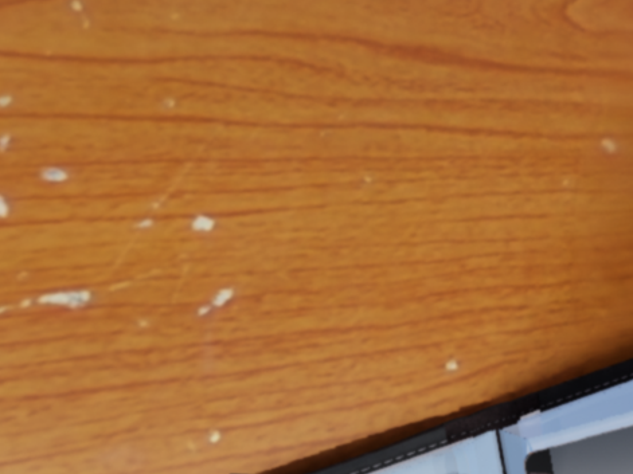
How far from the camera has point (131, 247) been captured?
22.7cm

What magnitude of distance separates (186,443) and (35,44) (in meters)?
0.095

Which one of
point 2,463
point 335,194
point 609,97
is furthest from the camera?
point 609,97

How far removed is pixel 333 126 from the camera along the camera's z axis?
0.243 metres

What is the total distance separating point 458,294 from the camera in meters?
0.259

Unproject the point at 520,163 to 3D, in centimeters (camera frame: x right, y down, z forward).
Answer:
(5.4, -1.9, 26.3)

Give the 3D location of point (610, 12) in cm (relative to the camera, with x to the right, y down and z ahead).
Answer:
(8.0, -6.1, 27.1)

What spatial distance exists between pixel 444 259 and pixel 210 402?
6.9 cm

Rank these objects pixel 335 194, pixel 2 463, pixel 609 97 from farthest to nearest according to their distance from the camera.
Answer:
pixel 609 97 → pixel 335 194 → pixel 2 463

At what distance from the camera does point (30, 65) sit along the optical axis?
216 mm

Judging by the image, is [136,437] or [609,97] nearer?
[136,437]

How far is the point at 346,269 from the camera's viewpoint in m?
0.246

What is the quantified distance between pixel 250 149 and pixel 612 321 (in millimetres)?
115

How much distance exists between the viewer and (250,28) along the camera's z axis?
9.20 inches

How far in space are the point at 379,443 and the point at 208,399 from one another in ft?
0.152

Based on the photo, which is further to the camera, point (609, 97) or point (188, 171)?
point (609, 97)

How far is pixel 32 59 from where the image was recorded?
0.710 feet

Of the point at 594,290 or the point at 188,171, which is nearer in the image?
the point at 188,171

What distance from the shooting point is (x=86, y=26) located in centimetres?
22.0

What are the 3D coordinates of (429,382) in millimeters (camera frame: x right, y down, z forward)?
(29, 37, 257)

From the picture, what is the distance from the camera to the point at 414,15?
0.249 m

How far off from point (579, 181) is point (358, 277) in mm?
70

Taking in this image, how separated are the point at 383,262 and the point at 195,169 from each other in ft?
0.174
